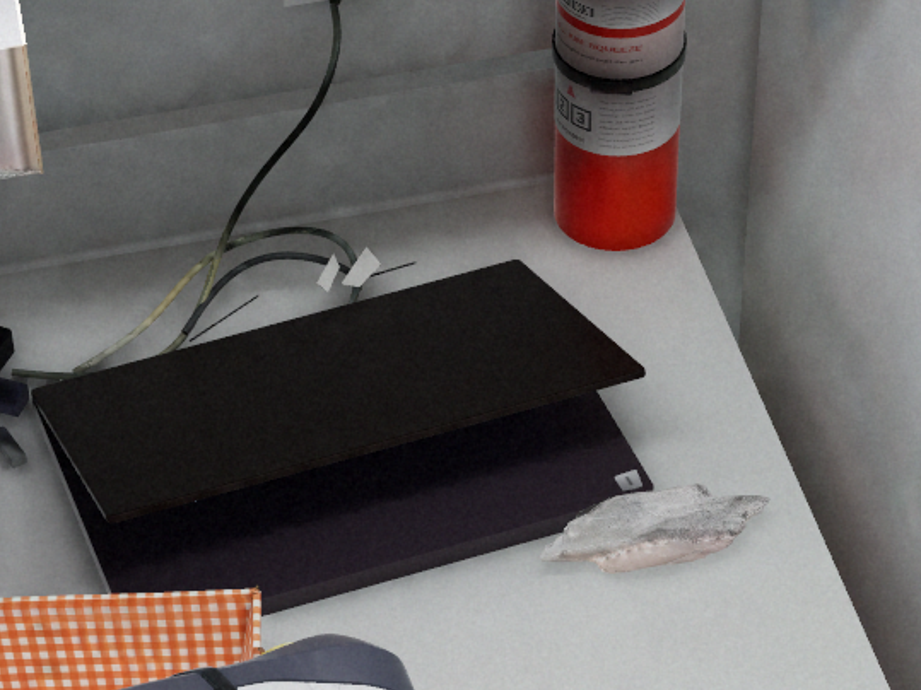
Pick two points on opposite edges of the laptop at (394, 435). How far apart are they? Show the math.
Actual size ≈ 37.3 cm
Edge pixels: (78, 520), (644, 369)
Size in the image = √((644 - 78)² + (520 - 369)²) = 586 px
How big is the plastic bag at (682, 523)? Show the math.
Actual size ≈ 13.8 cm
Edge pixels: (545, 546), (762, 511)
Size in the image = √((762 - 545)² + (546 - 511)²) = 220 px
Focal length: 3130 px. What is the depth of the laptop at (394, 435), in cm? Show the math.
Distance = focal length · actual size / size in the image = 3130 · 37.3 / 586 = 199.2 cm
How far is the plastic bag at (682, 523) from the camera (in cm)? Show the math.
Distance = focal length · actual size / size in the image = 3130 · 13.8 / 220 = 196.3 cm
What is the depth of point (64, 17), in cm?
211.8
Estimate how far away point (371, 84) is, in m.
2.184
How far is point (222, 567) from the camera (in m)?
1.983
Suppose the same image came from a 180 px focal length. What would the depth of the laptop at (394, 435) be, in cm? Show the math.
Distance = focal length · actual size / size in the image = 180 · 37.3 / 586 = 11.5 cm
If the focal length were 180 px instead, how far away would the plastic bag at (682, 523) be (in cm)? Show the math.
Distance = focal length · actual size / size in the image = 180 · 13.8 / 220 = 11.3 cm
